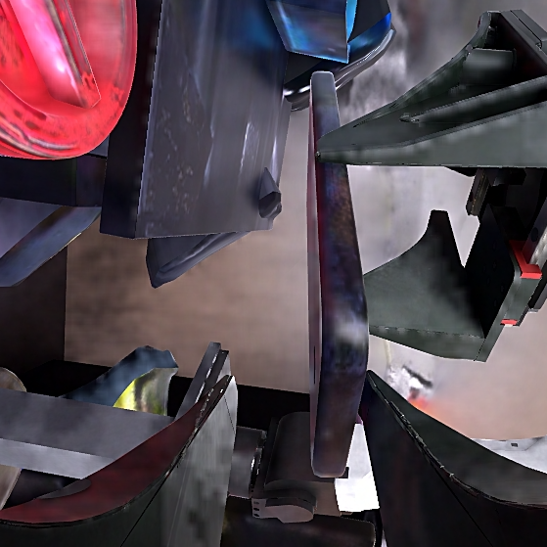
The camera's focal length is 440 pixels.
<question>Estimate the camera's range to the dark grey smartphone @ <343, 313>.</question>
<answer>9.7cm</answer>
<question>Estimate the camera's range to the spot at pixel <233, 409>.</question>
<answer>13.7cm</answer>
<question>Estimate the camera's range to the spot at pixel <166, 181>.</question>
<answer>40.7cm</answer>
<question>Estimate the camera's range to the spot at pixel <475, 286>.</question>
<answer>21.0cm</answer>
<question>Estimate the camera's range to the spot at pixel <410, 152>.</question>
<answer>13.6cm</answer>
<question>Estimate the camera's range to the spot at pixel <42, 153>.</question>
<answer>23.3cm</answer>
